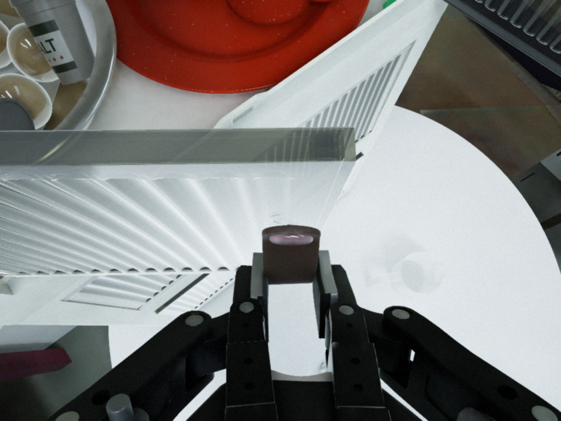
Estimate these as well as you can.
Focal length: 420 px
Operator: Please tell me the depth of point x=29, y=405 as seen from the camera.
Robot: 1471 mm
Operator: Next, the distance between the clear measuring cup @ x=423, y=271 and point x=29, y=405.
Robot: 1423 mm
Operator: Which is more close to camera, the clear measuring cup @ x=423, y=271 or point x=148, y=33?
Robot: point x=148, y=33
